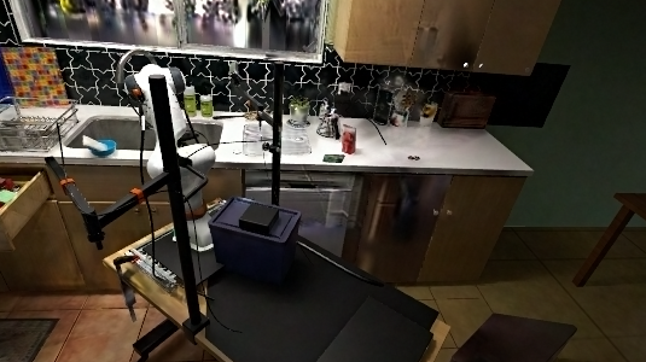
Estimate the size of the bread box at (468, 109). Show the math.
Actual size ~ 33.5 cm
Endpoints: (441, 108), (491, 111)
Apparent size = sqrt((491 - 441)**2 + (111 - 108)**2) = 50 px
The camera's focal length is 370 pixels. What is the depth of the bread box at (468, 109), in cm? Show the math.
Distance = focal length * actual size / apparent size = 370 * 33.5 / 50 = 247.9 cm
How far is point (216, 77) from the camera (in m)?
2.183
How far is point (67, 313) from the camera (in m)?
2.046
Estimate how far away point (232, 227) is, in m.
1.333
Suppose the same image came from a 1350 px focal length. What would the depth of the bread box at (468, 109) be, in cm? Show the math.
Distance = focal length * actual size / apparent size = 1350 * 33.5 / 50 = 904.5 cm
